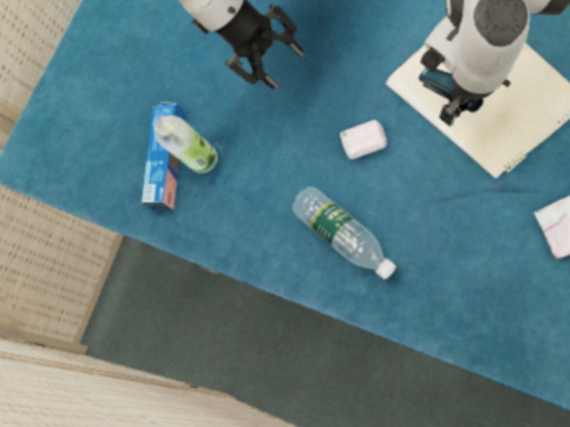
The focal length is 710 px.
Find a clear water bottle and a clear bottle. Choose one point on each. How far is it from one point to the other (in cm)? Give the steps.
Clear water bottle: pixel (348, 240), depth ≈ 124.2 cm
Clear bottle: pixel (181, 133), depth ≈ 128.8 cm
Gap across the image ≈ 35.6 cm
Depth gap = 128.8 - 124.2 = 4.6 cm
Distance = √(gap across the image² + depth gap²) = √(35.6² + 4.6²) = 35.9 cm
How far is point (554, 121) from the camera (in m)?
1.271
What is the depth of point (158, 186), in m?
1.393
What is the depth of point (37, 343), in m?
1.992
